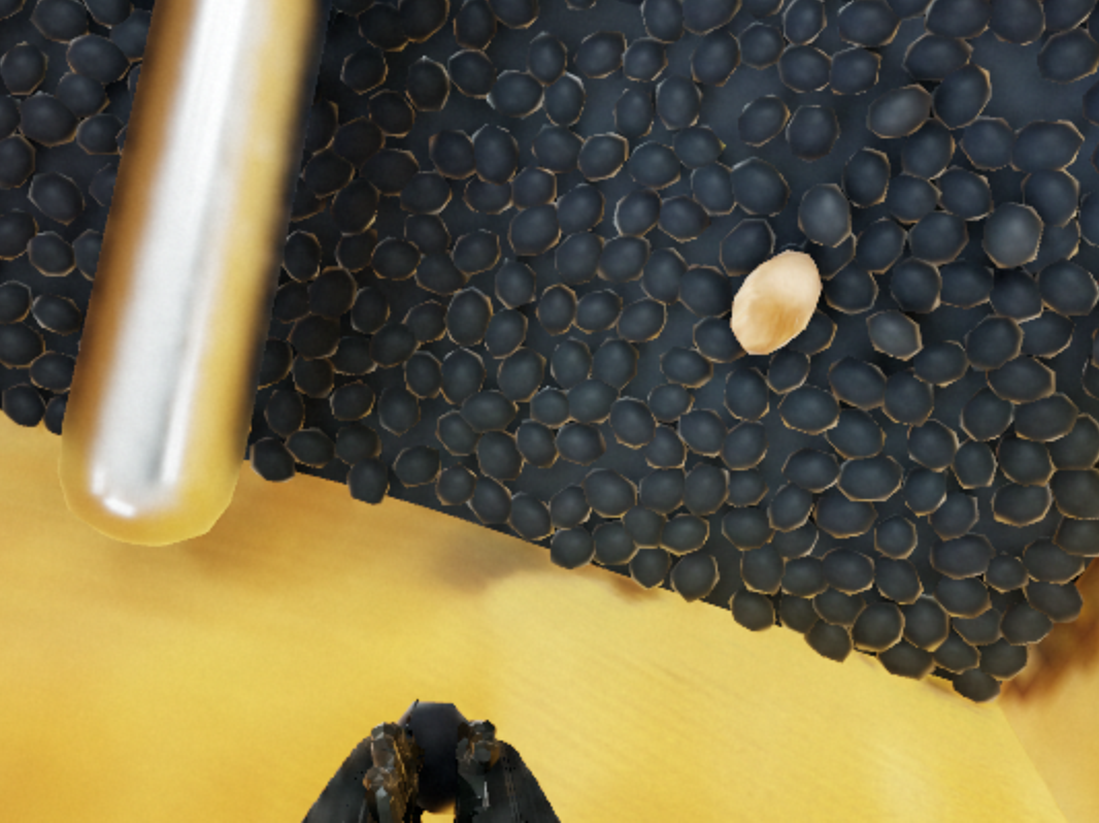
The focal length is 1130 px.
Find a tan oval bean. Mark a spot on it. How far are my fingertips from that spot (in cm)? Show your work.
Where the fingertips would meet: pixel (435, 787), depth ≈ 9.8 cm
Tan oval bean: pixel (796, 281), depth ≈ 16.9 cm
Ahead = object depth − fingertip depth = 16.9 − 9.8 = 7.1 cm
Right of the fingertips ≈ 5.4 cm
Down from the fingertips ≈ -5.2 cm
Straight-line distance = √(ahead² + right² + down²) = √(7.1² + 5.4² + (-5.2)²) = 10.3 cm
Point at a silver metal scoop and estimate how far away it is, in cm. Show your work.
Location: (209, 258)
Edge pixels: (101, 245), (278, 280)
Size in pixels = √((278 − 101)² + (280 − 245)²) = 180 px
Real size ≈ 2.2 cm
Depth = focal length × real size ÷ size in pixels = 1130 × 2.2 ÷ 180 = 13.8 cm
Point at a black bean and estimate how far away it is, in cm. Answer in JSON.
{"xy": [1019, 229], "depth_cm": 16.1}
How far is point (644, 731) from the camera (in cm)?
16.6
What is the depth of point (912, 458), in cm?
18.1
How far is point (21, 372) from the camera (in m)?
0.195
